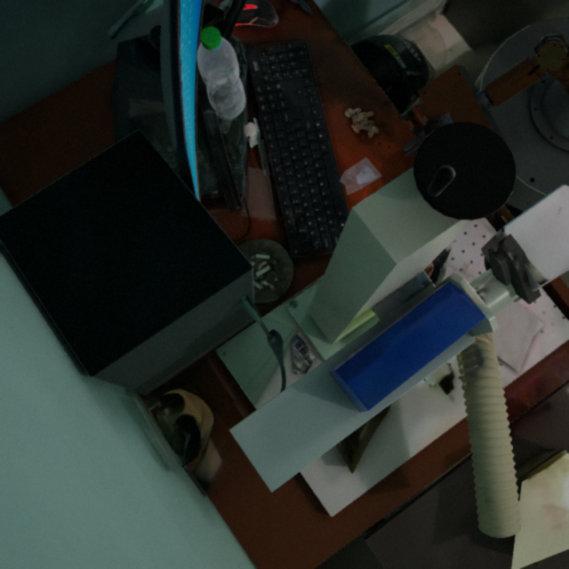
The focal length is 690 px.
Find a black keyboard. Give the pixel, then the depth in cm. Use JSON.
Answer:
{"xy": [301, 127], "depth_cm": 134.6}

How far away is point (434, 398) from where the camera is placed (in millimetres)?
1248

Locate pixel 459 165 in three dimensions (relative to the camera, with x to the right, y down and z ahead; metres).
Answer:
(0.168, -0.114, 0.666)

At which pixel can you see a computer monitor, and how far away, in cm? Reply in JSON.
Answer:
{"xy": [180, 101], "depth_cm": 84.4}

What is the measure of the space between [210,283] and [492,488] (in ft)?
1.82

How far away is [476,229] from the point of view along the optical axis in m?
1.32

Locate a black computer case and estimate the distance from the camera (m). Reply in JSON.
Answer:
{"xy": [140, 281], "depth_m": 0.865}

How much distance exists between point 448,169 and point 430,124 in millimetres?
638

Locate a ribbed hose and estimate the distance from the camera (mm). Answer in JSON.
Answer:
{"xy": [492, 452], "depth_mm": 1068}

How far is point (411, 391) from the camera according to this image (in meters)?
1.25

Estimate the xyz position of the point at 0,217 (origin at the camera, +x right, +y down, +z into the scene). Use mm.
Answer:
(-359, -85, 876)

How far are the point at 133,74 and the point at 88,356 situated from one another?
0.66 m

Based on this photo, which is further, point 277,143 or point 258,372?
point 277,143

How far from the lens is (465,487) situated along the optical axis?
1236 mm

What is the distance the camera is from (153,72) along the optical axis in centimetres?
130.0

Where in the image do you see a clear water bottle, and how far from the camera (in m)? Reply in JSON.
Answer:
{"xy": [225, 60], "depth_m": 1.105}

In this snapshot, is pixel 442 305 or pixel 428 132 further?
pixel 428 132

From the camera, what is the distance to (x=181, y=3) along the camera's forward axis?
91.7 cm

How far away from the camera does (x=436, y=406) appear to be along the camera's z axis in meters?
1.25

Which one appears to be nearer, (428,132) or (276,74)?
(428,132)

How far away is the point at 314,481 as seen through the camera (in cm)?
121.0

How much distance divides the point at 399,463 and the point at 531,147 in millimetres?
1008
